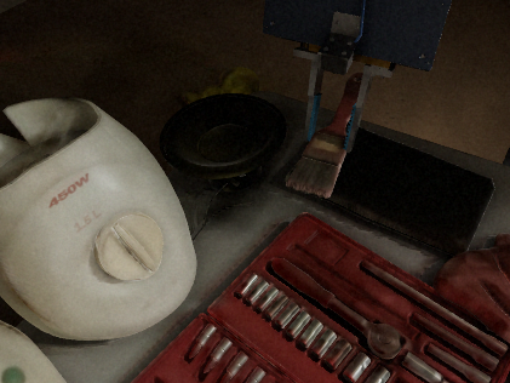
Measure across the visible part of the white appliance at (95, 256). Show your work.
Actual span ≈ 18.9 cm
Edge pixels: (19, 139), (144, 329)
Span in the image = √((144 − 19)² + (329 − 139)²) = 227 px
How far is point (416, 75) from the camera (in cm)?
191.4
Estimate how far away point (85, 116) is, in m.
0.34
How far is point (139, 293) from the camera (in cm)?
32.6
